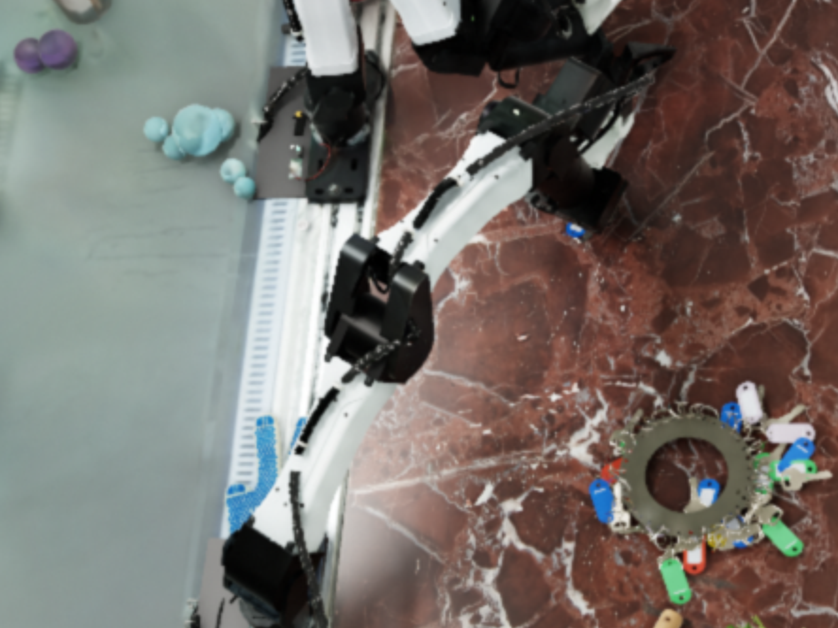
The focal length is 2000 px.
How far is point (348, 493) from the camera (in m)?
2.163
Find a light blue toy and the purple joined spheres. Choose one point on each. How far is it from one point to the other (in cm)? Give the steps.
Light blue toy: pixel (189, 127), depth ≈ 231.0 cm
Purple joined spheres: pixel (57, 51), depth ≈ 241.9 cm
Difference across the image ≈ 20.5 cm
Depth difference = 241.9 − 231.0 = 10.9 cm
Distance = √(difference across the image² + depth difference²) = √(20.5² + 10.9²) = 23.2 cm
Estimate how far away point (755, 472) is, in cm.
206.3
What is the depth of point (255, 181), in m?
2.334
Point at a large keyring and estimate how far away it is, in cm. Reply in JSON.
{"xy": [721, 523], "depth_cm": 205.8}
